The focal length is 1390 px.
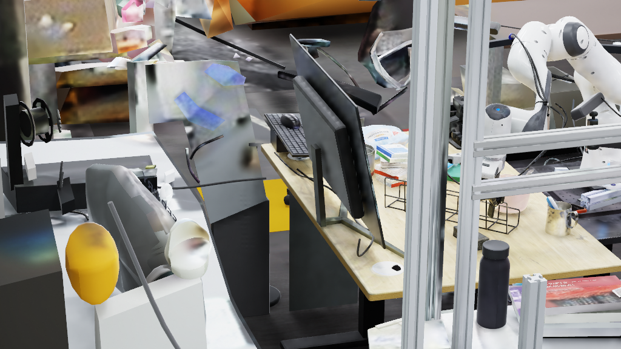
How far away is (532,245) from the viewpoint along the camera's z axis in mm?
4048

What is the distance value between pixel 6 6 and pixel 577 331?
2472 mm

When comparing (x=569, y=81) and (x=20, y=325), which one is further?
(x=569, y=81)

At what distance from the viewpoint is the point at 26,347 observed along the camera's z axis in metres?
3.175

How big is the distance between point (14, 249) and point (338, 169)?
1032mm

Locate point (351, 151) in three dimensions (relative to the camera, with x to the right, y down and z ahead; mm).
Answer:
(113, -63, 3844)

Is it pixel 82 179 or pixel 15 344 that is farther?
pixel 82 179

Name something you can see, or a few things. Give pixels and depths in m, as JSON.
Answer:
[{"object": "black monitor", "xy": [325, 109], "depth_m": 3.944}, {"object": "thick book", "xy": [598, 315], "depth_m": 3.521}, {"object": "black bottle", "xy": [500, 268], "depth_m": 3.600}]

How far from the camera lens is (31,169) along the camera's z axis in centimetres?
430.8

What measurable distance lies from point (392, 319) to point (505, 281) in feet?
5.449

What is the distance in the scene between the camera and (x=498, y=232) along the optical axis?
412.8 cm

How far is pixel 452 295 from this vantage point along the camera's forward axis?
543.6 cm

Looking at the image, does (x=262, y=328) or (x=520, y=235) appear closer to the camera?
(x=520, y=235)

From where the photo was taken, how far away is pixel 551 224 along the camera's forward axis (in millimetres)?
4104

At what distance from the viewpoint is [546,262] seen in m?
3.939

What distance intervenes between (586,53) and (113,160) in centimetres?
154.4

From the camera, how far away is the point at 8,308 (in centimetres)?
315.2

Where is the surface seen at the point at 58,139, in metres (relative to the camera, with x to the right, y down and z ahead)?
(-0.904, -0.125, 4.990)
